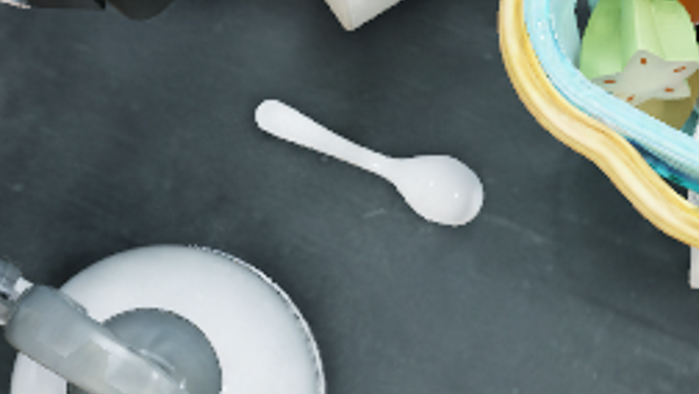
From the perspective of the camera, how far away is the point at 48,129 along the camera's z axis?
0.661 metres

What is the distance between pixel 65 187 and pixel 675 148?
0.889ft

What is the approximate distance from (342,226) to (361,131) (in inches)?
1.65

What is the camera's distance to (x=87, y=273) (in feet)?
1.960

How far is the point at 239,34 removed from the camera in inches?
26.23

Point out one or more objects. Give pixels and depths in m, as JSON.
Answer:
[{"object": "white rounded container", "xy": [264, 387], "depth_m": 0.574}]

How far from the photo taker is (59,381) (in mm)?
570

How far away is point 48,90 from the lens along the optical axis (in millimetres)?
664

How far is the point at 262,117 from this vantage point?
0.648m

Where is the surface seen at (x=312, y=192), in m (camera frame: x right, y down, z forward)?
(-0.016, -0.002, 0.651)

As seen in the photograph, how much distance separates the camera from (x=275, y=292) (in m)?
0.610

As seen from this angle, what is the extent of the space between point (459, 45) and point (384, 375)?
147 mm

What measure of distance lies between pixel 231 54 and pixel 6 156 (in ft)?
0.343

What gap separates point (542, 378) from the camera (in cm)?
63.1

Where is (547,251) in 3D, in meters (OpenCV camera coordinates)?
(0.084, 0.023, 0.642)
